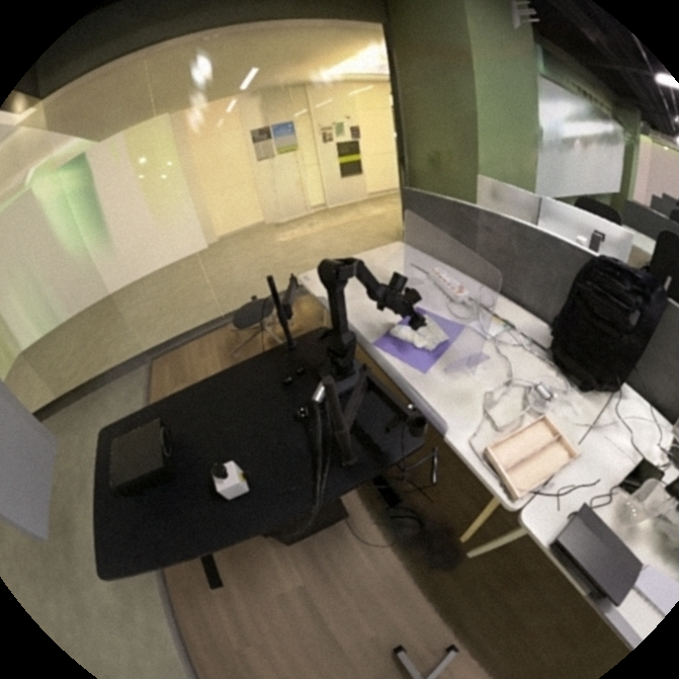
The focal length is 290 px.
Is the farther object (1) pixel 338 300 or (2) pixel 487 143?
(2) pixel 487 143

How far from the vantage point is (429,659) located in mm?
637

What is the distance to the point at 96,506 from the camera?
0.666 metres

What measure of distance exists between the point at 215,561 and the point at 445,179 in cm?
324.3

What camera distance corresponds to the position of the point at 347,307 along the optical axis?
1375 millimetres

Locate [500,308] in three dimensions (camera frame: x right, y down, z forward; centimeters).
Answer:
(75.1, -14.9, 120.4)

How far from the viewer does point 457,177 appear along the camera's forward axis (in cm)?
206.1

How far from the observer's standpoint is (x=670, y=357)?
0.530 metres

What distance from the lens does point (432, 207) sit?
1.472m

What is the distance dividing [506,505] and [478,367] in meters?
0.510

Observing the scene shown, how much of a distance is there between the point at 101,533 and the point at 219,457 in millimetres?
563

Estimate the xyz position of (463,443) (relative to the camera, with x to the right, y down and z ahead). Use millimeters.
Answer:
(365, 307, 759)

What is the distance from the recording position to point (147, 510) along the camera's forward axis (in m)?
0.672

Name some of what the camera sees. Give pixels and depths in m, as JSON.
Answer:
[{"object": "purple sheet", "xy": [408, 350], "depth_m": 1.090}, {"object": "dark grey slab", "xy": [582, 533], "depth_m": 0.416}, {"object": "black backpack", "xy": [614, 314], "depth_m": 0.611}, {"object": "wooden tray", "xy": [533, 445], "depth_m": 0.689}, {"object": "clear divider panel", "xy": [451, 269], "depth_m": 0.955}]

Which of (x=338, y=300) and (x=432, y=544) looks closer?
(x=338, y=300)

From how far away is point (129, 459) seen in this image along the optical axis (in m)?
0.726

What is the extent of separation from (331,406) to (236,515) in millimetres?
456

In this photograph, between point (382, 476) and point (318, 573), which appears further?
point (382, 476)
